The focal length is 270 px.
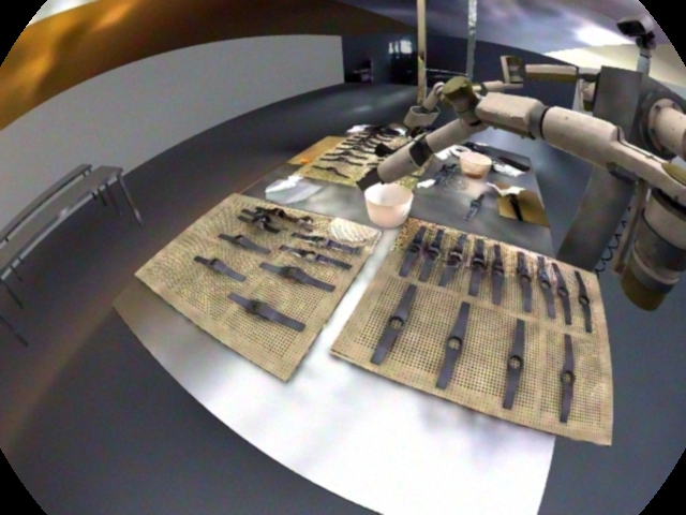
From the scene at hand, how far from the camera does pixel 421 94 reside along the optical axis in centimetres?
128.7

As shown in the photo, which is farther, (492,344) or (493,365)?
(492,344)

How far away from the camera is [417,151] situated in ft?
1.581

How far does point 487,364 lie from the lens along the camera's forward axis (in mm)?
439

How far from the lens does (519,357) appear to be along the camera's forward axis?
1.390 feet

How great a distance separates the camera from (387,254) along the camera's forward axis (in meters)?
0.674

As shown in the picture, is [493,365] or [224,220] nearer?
[493,365]

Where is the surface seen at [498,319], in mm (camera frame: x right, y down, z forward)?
(334, 132, 502)

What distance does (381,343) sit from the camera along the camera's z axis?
48.0 centimetres

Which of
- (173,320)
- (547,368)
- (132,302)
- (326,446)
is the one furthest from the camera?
(132,302)

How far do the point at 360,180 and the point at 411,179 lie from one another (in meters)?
0.433

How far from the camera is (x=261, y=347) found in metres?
0.498

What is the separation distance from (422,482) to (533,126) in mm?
524

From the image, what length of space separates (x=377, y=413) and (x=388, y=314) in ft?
0.670

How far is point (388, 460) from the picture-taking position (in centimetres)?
33.6

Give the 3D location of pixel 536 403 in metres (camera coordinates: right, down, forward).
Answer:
(0.353, 0.267, 0.354)

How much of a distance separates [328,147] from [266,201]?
1.814 ft
